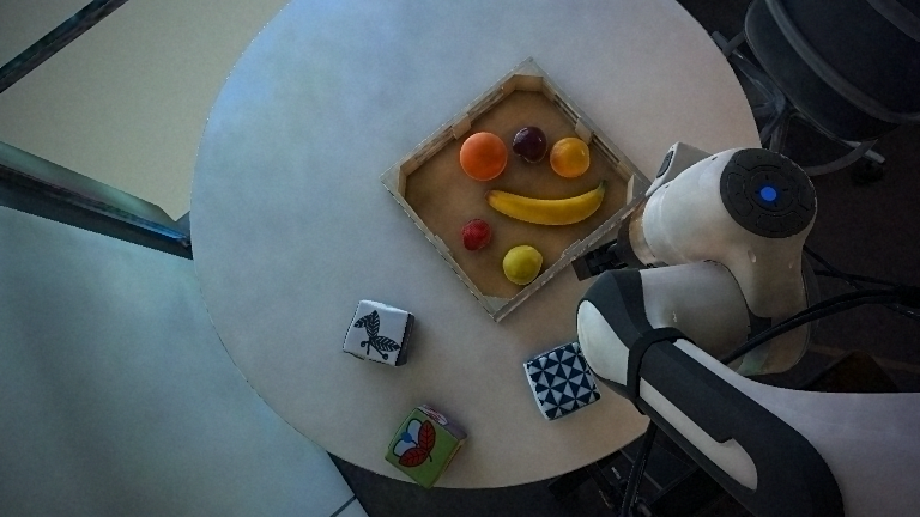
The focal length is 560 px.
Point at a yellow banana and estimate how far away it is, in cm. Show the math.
Location: (500, 199)
Edges: (498, 210), (602, 199)
Size in the image = sqrt((602 - 498)^2 + (210 - 199)^2) = 105 px
Real size ≈ 15.4 cm
Depth = focal length * real size / size in the image = 560 * 15.4 / 105 = 82.1 cm
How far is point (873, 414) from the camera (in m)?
0.265
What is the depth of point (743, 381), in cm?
31.9
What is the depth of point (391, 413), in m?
0.845
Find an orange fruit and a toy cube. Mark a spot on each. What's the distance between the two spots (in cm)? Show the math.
Orange fruit: at (491, 150), depth ≈ 81.8 cm
Toy cube: at (381, 335), depth ≈ 78.3 cm
Offset in the image plane ≈ 30.9 cm
Depth offset = 81.8 - 78.3 = 3.5 cm
Distance = sqrt(offset in the image plane^2 + depth offset^2) = sqrt(30.9^2 + 3.5^2) = 31.1 cm
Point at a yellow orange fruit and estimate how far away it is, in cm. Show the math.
Location: (568, 154)
Edges: (550, 157), (589, 157)
Size in the image = 589 - 550 = 39 px
Real size ≈ 5.7 cm
Depth = focal length * real size / size in the image = 560 * 5.7 / 39 = 81.8 cm
